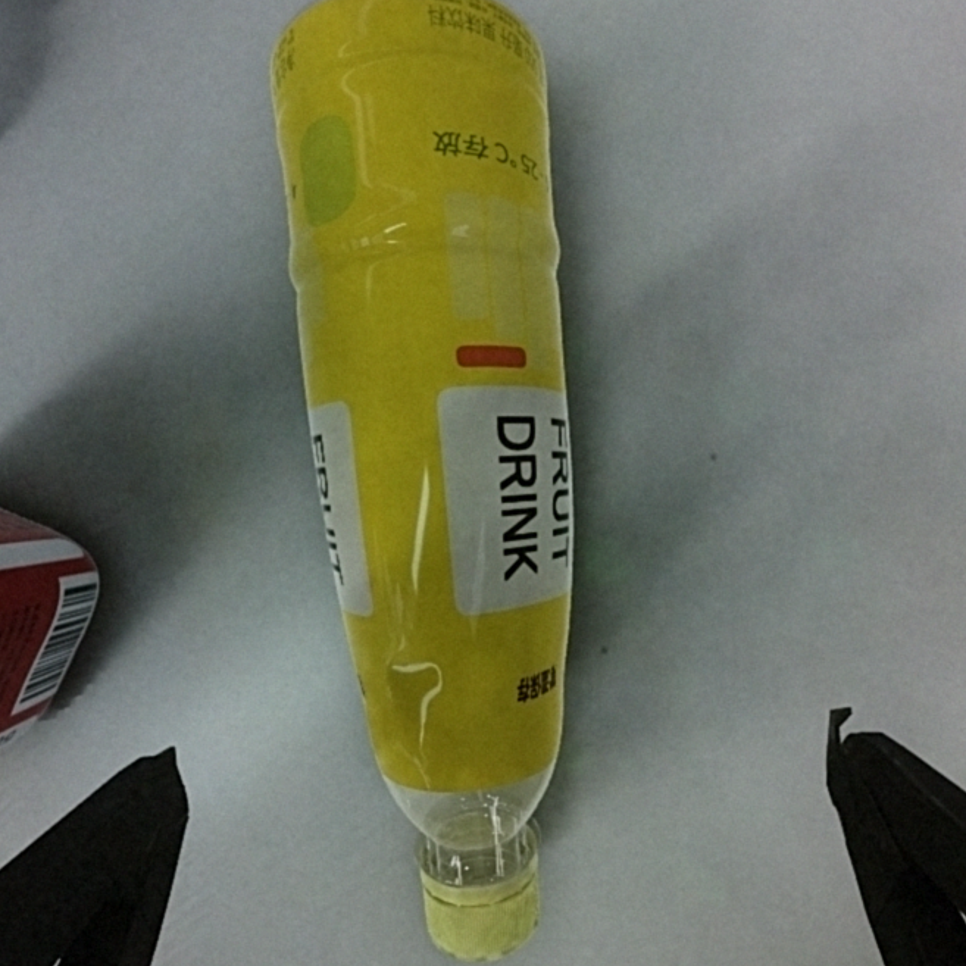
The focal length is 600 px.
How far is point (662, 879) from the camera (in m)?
0.18
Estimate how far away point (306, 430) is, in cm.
18.7
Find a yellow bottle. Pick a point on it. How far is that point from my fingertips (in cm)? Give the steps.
Where the fingertips would meet: pixel (505, 780), depth ≈ 9.4 cm
Yellow bottle: pixel (419, 388), depth ≈ 12.2 cm
Ahead = object depth − fingertip depth = 12.2 − 9.4 = 2.8 cm
Right of the fingertips ≈ -1.7 cm
Down from the fingertips ≈ -6.5 cm
Distance = √(ahead² + right² + down²) = √(2.8² + (-1.7)² + (-6.5)²) = 7.3 cm
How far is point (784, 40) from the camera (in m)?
0.19
